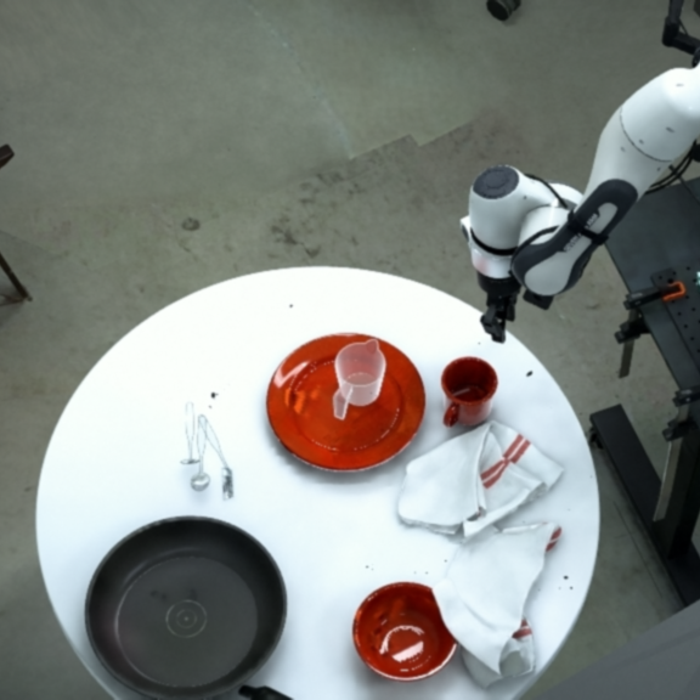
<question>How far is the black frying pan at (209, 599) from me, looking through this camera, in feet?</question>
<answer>12.9 feet.</answer>
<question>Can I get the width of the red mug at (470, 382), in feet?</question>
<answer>0.3 feet.</answer>
